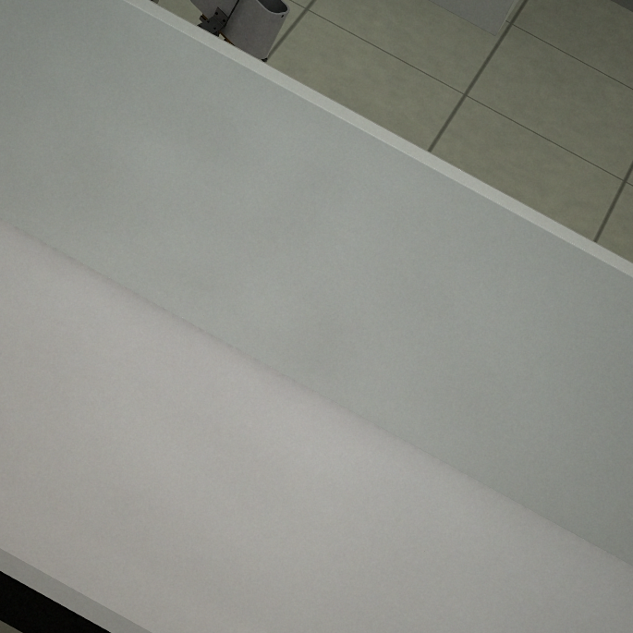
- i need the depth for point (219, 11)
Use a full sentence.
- Measured from the camera, point (219, 11) is 3.88 metres away.
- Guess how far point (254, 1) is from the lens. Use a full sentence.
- Seen from the camera, point (254, 1) lies at a depth of 3.83 metres.
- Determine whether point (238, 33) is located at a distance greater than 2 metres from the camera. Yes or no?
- yes
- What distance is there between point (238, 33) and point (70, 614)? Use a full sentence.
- Point (238, 33) and point (70, 614) are 0.92 metres apart.
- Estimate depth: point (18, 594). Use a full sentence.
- From the viewpoint of this photo, point (18, 594) is 4.02 metres away.
